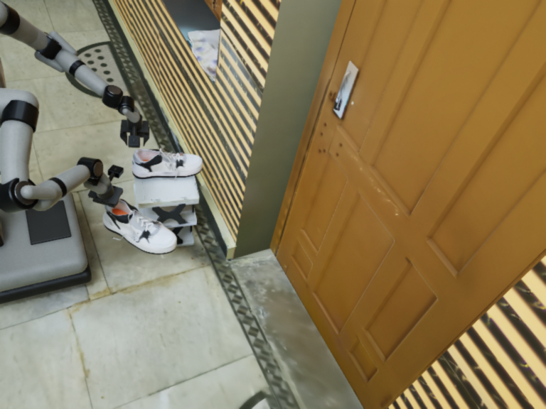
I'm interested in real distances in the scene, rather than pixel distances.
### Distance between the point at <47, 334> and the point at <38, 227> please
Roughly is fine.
The distance of the point at <47, 334> from the point at <38, 227> is about 0.4 meters.

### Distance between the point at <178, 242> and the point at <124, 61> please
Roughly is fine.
The distance of the point at <178, 242> from the point at <124, 61> is about 1.5 meters.

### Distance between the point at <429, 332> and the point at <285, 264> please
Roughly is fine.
The distance of the point at <429, 332> from the point at <285, 264> is about 0.9 meters.

